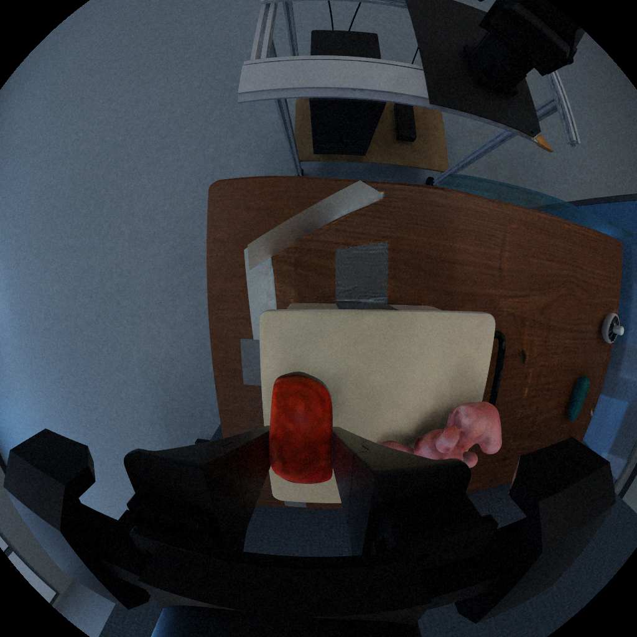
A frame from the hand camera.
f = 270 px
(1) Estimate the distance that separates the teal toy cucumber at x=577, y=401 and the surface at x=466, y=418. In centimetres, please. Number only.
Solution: 33.0
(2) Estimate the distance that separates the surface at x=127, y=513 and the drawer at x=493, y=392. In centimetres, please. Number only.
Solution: 29.1
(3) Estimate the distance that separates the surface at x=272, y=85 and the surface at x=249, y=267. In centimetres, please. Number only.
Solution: 19.7
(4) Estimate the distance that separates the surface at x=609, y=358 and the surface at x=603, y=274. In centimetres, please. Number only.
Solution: 15.1
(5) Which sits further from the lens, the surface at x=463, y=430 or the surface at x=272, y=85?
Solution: surface at x=272, y=85
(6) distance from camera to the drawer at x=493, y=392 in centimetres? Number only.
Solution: 22.5
